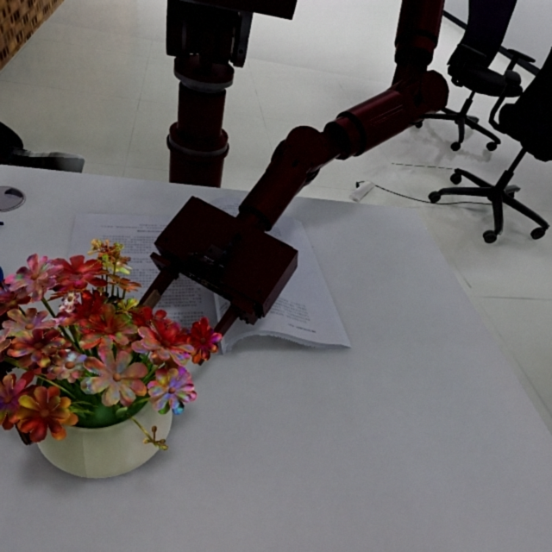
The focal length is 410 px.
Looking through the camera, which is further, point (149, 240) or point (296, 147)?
point (149, 240)

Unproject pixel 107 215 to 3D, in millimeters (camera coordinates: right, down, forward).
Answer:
(-254, -92, 624)

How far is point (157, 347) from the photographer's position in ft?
0.914

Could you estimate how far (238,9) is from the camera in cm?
73.9

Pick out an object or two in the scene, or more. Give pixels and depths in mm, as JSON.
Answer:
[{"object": "cream flower pot", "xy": [100, 388], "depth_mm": 253}]

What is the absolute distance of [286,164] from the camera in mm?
492

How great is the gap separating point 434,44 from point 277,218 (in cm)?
47.5

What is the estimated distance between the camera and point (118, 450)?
0.347 meters

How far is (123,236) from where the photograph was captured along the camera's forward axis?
1.961 ft

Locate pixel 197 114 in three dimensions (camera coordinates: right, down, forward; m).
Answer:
(-0.168, -0.344, 0.879)

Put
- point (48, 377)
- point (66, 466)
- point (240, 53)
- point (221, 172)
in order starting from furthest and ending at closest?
point (221, 172)
point (240, 53)
point (66, 466)
point (48, 377)

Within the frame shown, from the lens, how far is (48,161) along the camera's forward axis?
1616mm

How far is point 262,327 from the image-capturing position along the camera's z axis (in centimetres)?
47.6

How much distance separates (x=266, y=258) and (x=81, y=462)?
0.251 metres

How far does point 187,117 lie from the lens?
2.918 ft

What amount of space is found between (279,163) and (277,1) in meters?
0.401

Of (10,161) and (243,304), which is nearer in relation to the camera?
(243,304)

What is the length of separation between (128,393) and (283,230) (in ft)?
1.451
